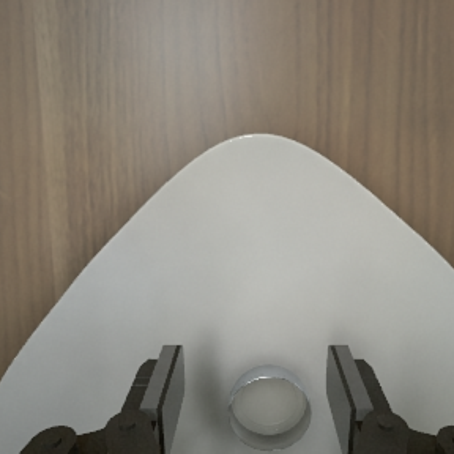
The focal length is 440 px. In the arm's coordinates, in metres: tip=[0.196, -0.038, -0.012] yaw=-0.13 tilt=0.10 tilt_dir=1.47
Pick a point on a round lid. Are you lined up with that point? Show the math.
Round lid: at (256, 402)
Where the gripper would land: (255, 319)
Offset right in the image ≈ 0.000 m
Offset up in the image ≈ -0.042 m
Image right, in the arm's axes = (cos(yaw), sin(yaw)) = (cos(-0.13), sin(-0.13)) = (0.992, -0.130)
Image up, in the arm's axes = (-sin(yaw), cos(yaw)) = (0.130, 0.992)
Move = offset right · image right + offset up · image up = 0.000 · (0.992, -0.130) + (-0.042) · (0.130, 0.992) = (-0.005, -0.042) m
New position = tip + move = (0.196, -0.038) + (-0.005, -0.042) = (0.191, -0.080) m
Distance to move = √((-0.005)² + (-0.042)²) = 0.042 m
Lined up (within 0.02 m)? 0.042 ≥ 0.02, so no
